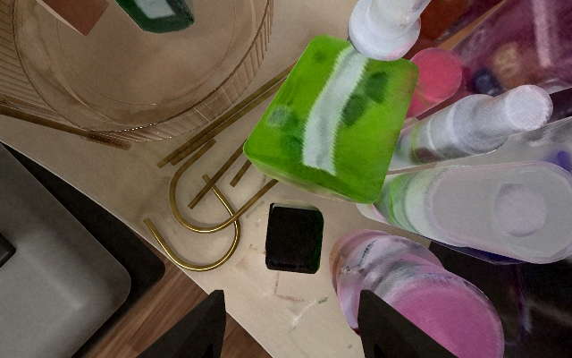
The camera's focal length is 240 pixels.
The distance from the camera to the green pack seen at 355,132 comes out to 139 mm.
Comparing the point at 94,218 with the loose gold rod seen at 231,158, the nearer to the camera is the loose gold rod seen at 231,158.
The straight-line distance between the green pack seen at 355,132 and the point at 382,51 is 52 mm.
